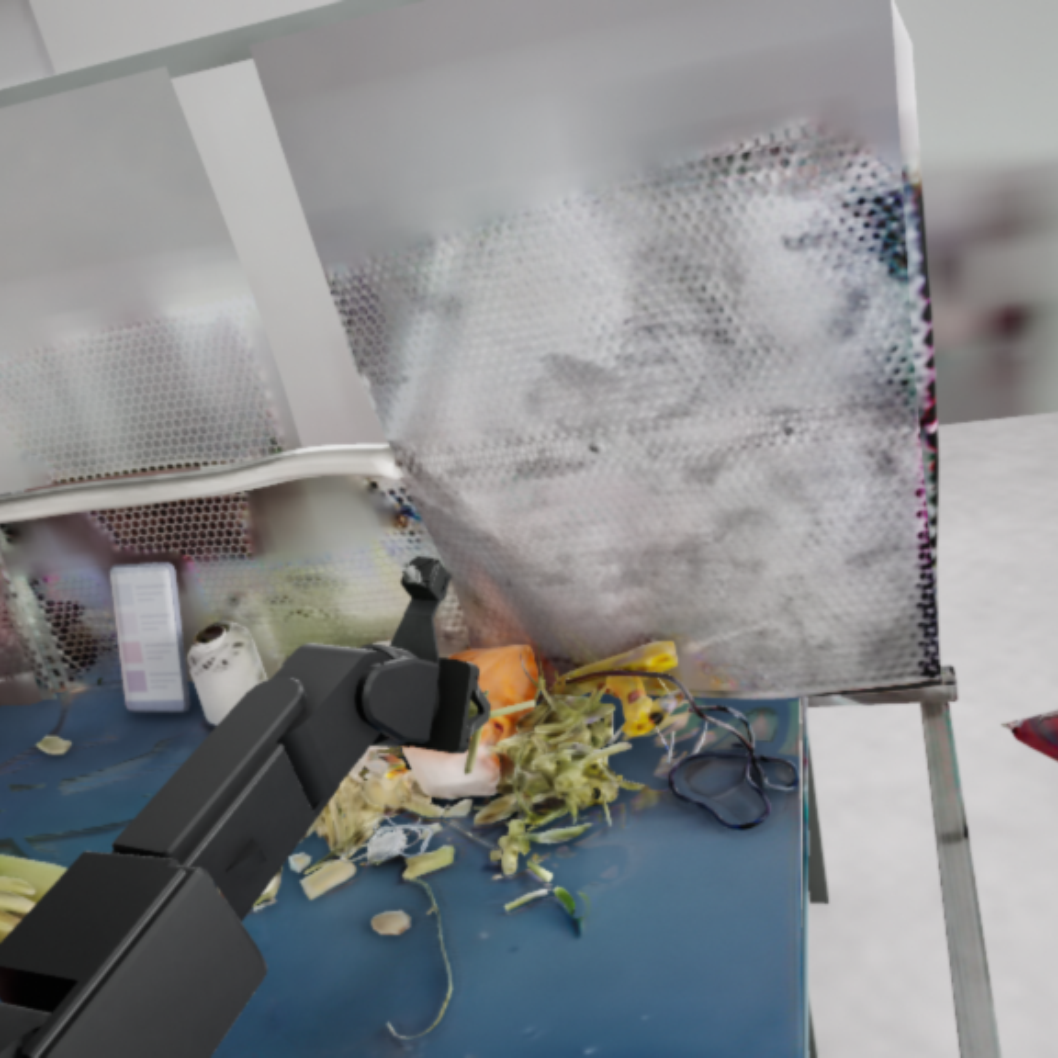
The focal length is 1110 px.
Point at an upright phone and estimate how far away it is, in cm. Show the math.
Location: (157, 654)
Edge pixels: (141, 564), (158, 712)
Apparent span = √((158 - 141)² + (712 - 564)²) = 149 px
Physical span ≈ 16.3 cm
Depth = focal length × physical span / apparent span = 1110 × 16.3 / 149 = 121.4 cm
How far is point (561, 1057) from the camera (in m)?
0.715
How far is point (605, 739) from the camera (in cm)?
99.6
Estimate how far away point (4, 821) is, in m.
1.095
